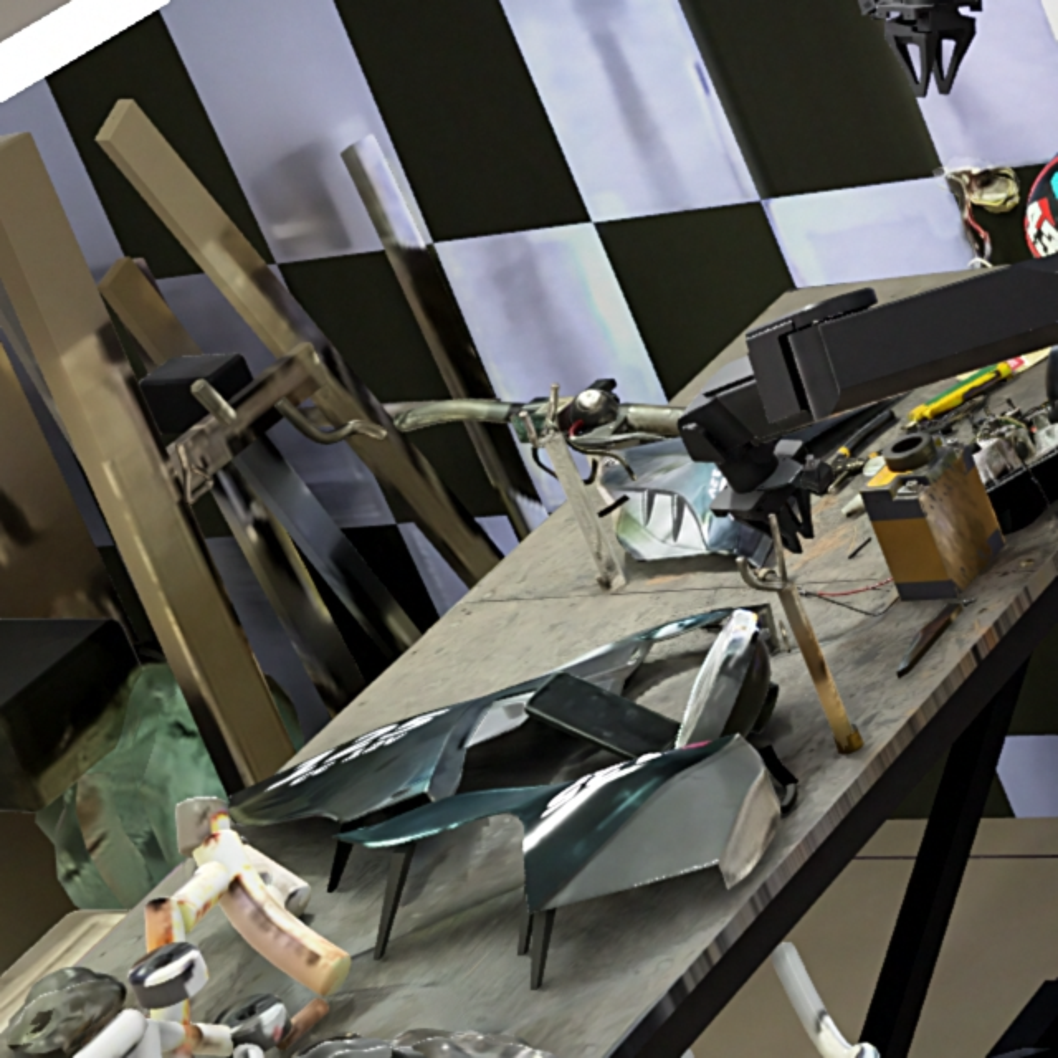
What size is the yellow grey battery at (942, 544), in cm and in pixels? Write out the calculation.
Real span ≈ 13.8 cm
Edge pixels: (914, 469), (961, 593)
Span in pixels = √((961 − 914)² + (593 − 469)²) = 133 px
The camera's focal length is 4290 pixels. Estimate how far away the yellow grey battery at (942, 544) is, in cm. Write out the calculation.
Distance from the camera = focal length × real span / span in pixels = 4290 × 13.8 / 133 = 445.1 cm
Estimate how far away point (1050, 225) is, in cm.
480.6
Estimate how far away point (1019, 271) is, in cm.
403.7
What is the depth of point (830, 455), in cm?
487.5
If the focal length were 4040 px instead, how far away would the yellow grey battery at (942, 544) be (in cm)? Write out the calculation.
Distance from the camera = focal length × real span / span in pixels = 4040 × 13.8 / 133 = 419.2 cm
